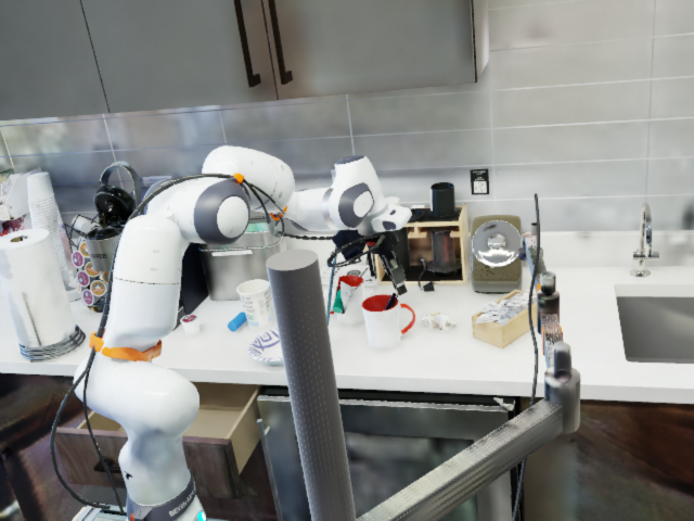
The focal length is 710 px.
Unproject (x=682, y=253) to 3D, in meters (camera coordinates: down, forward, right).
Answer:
(-0.019, 1.934, 0.910)

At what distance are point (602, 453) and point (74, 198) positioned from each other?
1.815 m

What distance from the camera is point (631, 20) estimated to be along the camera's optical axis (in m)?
1.752

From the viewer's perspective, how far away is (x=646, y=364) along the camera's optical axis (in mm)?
1552

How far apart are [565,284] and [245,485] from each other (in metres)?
1.017

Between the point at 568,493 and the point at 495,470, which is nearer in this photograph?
the point at 495,470

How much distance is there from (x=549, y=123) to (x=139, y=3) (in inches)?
42.59

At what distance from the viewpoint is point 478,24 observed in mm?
1619

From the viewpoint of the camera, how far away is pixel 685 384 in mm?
1469

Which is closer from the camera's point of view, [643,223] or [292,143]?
[643,223]

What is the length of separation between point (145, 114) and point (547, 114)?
1195mm

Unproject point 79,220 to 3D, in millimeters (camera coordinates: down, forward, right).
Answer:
(-120, 2168, -812)

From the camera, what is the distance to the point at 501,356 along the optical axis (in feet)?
5.420

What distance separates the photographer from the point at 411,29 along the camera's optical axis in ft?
5.098

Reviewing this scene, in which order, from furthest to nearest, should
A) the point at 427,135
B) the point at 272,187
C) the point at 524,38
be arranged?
the point at 427,135
the point at 524,38
the point at 272,187

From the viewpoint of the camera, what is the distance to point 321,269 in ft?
7.272

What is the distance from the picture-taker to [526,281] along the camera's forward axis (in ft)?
6.503
